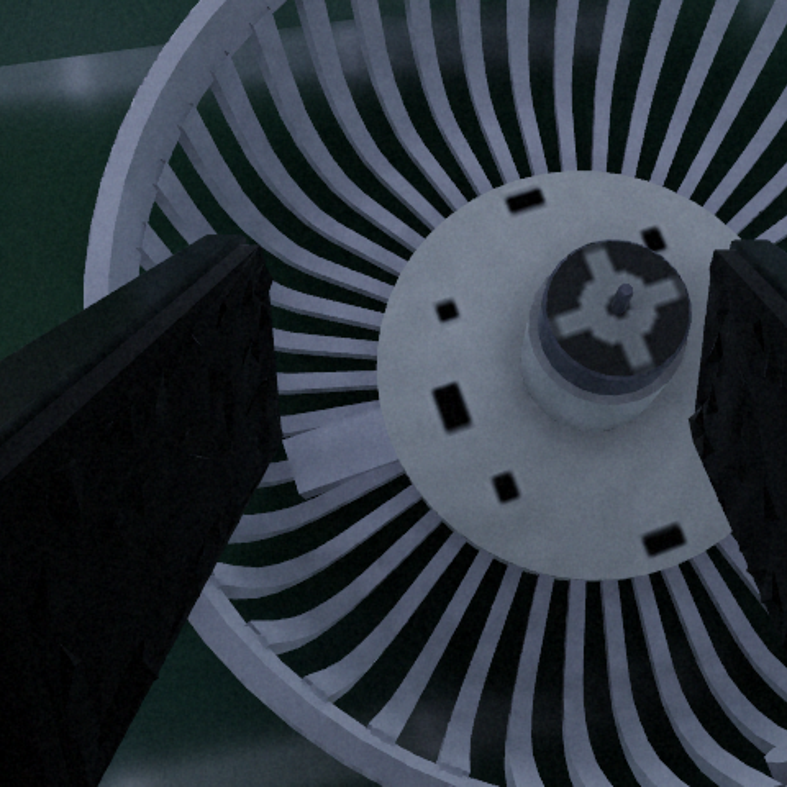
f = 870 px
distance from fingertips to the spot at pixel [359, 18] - 10.1 cm.
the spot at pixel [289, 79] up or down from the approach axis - Up.
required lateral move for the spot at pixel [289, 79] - Left.
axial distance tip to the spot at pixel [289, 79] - 8.4 cm.
